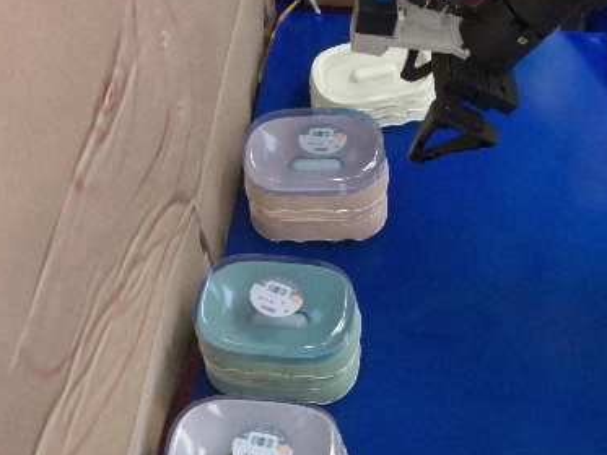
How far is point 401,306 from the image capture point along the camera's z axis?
85.0 cm

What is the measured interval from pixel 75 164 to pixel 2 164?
9.4 cm

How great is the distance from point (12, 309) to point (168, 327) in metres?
0.31

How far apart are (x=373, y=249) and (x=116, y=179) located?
345mm

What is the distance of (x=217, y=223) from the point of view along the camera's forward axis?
87.5cm

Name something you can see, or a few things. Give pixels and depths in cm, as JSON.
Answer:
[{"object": "green soap dish", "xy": [236, 364], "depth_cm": 75.2}, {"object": "peach soap dishes", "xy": [311, 203], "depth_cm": 84.1}]

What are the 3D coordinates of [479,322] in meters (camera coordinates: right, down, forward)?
(0.162, 0.087, 0.835)

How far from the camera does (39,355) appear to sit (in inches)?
20.44

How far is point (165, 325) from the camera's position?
755 mm

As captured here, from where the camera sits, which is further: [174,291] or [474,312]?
[474,312]

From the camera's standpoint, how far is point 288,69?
103.3 cm

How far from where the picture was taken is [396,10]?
2.228 feet

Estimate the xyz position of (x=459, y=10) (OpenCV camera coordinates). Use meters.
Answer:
(0.119, -0.166, 0.686)

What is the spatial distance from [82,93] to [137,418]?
0.27 meters

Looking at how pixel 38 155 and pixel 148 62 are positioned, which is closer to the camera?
pixel 38 155

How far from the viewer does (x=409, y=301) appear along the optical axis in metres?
0.85

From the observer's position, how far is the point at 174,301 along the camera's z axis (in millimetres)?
774
